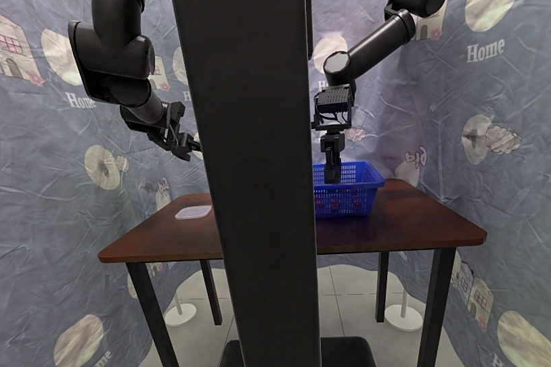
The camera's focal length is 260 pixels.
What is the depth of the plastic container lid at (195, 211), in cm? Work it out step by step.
Actual size ≈ 12.5 cm
Endpoints: (176, 214), (210, 210)
Apparent size = √((210 − 176)² + (214 − 210)²) = 34 px
Distance = focal length × actual size ÷ apparent size = 260 × 12.5 ÷ 34 = 95.6 cm
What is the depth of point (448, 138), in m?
0.793
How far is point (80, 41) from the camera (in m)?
0.455
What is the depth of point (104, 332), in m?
0.795
